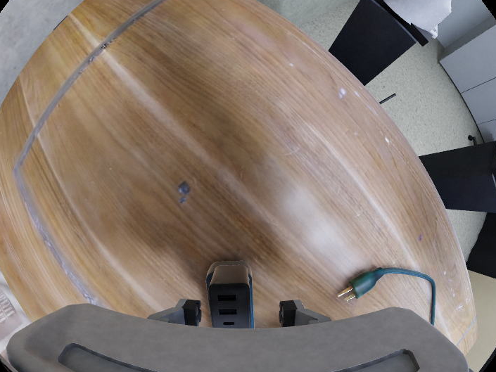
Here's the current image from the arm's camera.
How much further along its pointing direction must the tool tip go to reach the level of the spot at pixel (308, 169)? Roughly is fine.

8 cm in the pointing direction.

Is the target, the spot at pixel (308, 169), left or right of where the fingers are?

Going by the photo, right.

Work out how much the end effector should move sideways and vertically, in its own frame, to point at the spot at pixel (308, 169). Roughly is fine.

Move the gripper 7 cm to the right and 11 cm up.

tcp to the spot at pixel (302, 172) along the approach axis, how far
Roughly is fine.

Something like 8 cm.

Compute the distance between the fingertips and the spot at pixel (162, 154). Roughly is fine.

Around 17 cm to the spot at pixel (162, 154).

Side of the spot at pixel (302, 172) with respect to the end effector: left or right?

For the spot at pixel (302, 172), it's right.

